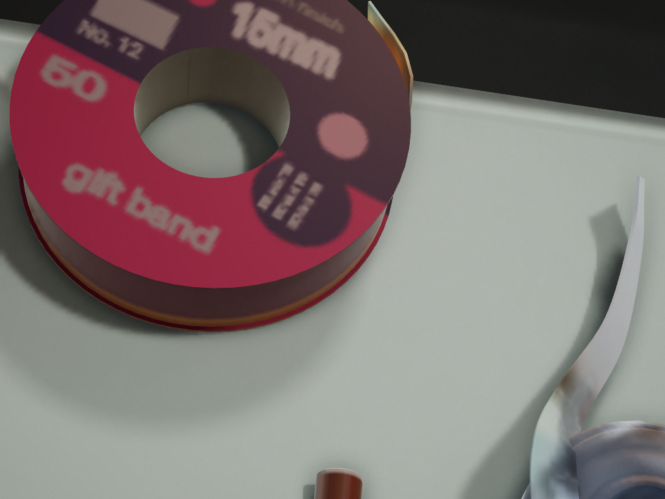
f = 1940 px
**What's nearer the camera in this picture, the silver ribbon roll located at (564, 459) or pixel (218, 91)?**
the silver ribbon roll located at (564, 459)

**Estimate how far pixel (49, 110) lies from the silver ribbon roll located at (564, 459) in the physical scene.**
5.5 inches

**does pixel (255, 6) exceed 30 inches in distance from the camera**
no

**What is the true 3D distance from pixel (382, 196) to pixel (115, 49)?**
2.8 inches

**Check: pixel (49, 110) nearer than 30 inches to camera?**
yes

